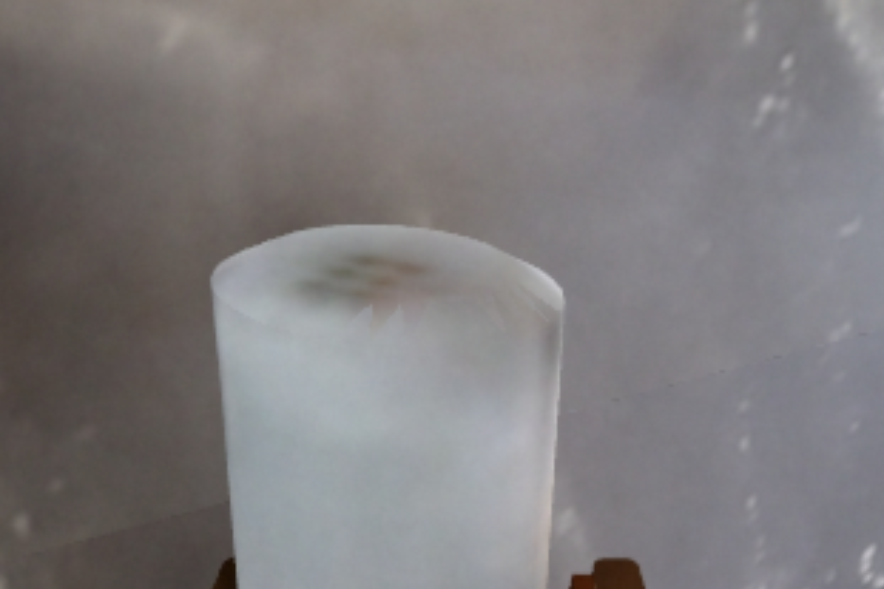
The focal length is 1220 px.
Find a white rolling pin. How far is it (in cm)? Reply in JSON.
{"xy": [387, 362], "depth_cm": 8.0}
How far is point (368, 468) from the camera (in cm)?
8.3
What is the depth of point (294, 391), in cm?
8.3
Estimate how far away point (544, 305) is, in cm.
8.8
